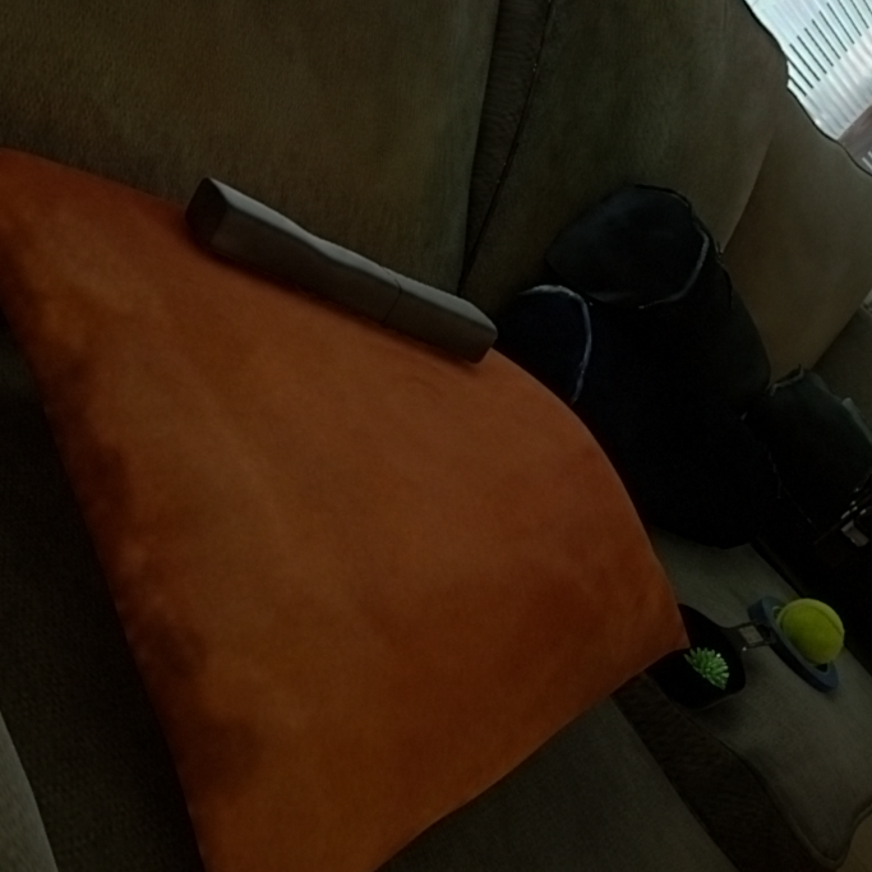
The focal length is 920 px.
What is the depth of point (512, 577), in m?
0.463
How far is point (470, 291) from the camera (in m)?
0.877
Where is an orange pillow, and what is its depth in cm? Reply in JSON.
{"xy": [386, 635], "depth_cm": 38.5}
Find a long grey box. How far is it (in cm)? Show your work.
Pixel: (429, 324)
Edges: (189, 203), (490, 348)
Size in pixels = √((490 − 189)² + (348 − 203)²) = 334 px
Actual size ≈ 19.3 cm
Distance = focal length × actual size / size in pixels = 920 × 19.3 / 334 = 53.2 cm
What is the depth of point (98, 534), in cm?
36.6
